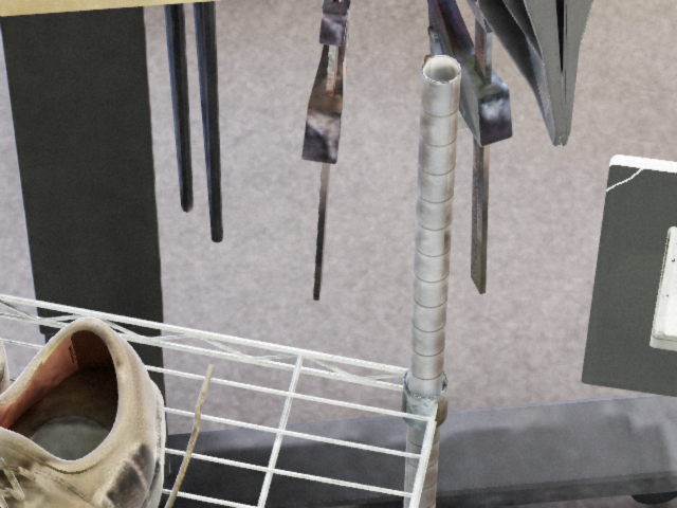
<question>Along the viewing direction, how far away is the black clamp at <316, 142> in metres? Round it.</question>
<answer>~1.6 m</answer>
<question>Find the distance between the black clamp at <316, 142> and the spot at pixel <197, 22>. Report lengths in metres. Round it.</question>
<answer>~0.4 m</answer>
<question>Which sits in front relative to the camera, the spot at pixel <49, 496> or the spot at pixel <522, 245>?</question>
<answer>the spot at pixel <49, 496></answer>
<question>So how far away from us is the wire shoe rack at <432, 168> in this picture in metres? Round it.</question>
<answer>~1.5 m</answer>
